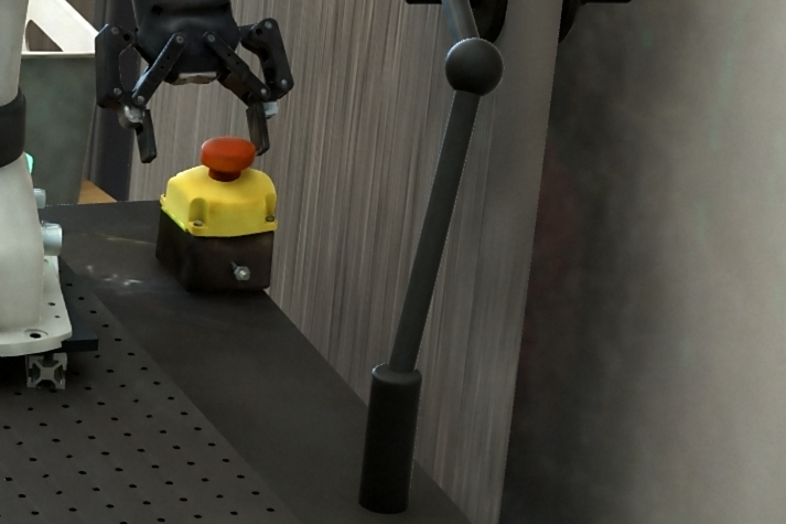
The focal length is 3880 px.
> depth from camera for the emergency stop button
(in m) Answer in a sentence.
From the viewpoint of this photo, the emergency stop button is 2.88 metres away.
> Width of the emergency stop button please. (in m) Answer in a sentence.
The estimated width of the emergency stop button is 0.09 metres.
